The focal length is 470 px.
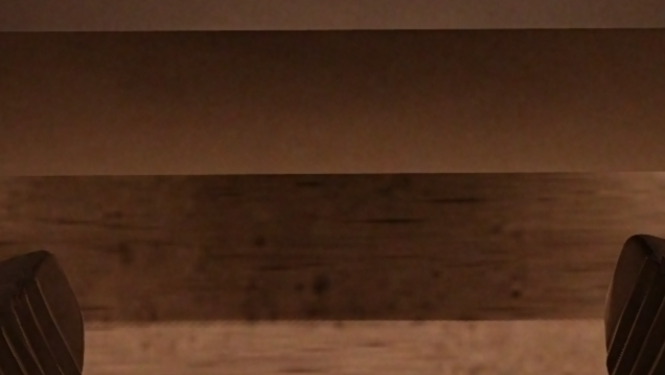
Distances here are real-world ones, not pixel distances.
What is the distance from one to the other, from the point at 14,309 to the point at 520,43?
0.105m

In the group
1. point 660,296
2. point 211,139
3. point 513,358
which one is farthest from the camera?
point 513,358

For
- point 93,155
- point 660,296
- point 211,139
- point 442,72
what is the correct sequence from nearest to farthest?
point 660,296 → point 442,72 → point 211,139 → point 93,155

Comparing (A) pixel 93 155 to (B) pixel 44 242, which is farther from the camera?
(B) pixel 44 242

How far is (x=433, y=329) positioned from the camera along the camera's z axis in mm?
344

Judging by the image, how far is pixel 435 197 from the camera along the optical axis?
0.361m

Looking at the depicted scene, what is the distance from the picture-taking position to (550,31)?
9.1 cm

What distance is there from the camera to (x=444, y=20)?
90mm

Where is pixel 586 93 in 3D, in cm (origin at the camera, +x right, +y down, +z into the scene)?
(6.7, -2.5, 12.3)

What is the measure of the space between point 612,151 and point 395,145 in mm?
88

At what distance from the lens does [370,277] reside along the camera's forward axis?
1.153 feet

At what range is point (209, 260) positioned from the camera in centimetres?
35.7

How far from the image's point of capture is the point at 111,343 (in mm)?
348

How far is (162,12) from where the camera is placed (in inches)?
3.61

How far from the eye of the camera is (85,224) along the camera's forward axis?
364 millimetres

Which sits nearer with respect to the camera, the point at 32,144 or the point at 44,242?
the point at 32,144

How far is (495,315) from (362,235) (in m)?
0.116

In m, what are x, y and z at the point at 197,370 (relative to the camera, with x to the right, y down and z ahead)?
(-0.100, 0.135, 0.343)

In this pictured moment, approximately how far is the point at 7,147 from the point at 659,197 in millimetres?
417

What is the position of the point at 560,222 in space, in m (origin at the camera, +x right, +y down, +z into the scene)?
(0.177, 0.027, 0.355)

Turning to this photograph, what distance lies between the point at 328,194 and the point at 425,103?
0.237 metres

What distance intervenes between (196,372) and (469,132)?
0.283 meters
